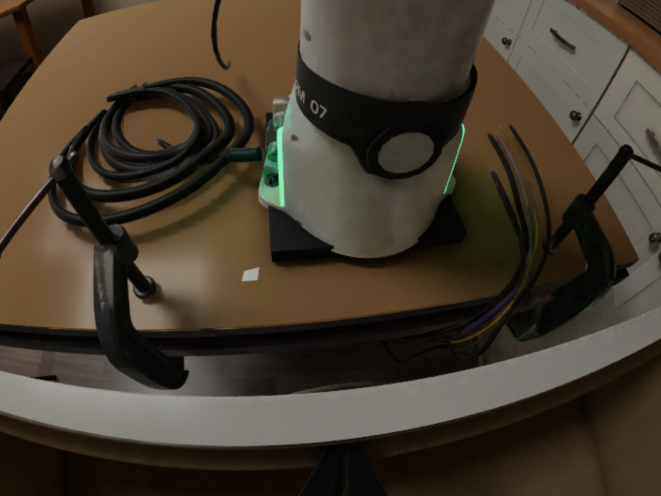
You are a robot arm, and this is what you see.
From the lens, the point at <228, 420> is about 0.114 meters away.
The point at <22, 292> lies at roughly 0.249 meters from the camera.
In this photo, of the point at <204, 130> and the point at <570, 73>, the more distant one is the point at <570, 73>.
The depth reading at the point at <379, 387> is 0.125 meters.
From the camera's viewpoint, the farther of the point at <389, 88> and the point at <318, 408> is the point at <389, 88>.
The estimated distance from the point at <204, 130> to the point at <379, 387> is 0.321 meters.
